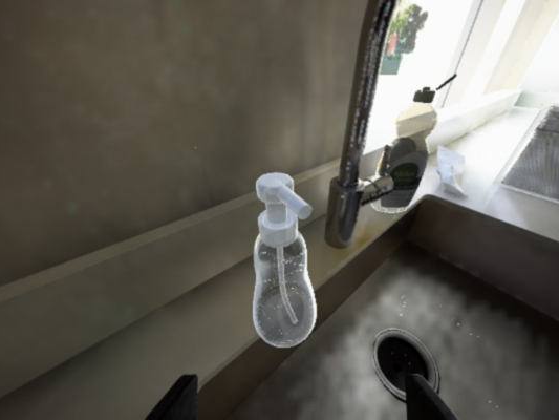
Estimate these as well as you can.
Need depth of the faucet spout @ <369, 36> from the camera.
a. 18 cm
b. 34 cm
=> a
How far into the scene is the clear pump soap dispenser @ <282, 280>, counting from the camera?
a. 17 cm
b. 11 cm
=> a
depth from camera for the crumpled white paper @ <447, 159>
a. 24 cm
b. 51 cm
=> b
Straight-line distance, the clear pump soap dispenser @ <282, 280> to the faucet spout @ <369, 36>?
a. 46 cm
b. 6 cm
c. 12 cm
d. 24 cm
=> d
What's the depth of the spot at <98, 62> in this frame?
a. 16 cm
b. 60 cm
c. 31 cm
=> a
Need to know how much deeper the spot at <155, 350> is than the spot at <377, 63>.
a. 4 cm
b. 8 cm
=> a
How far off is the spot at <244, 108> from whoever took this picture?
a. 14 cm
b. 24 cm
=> b
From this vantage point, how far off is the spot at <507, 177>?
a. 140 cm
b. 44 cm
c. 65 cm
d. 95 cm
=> b
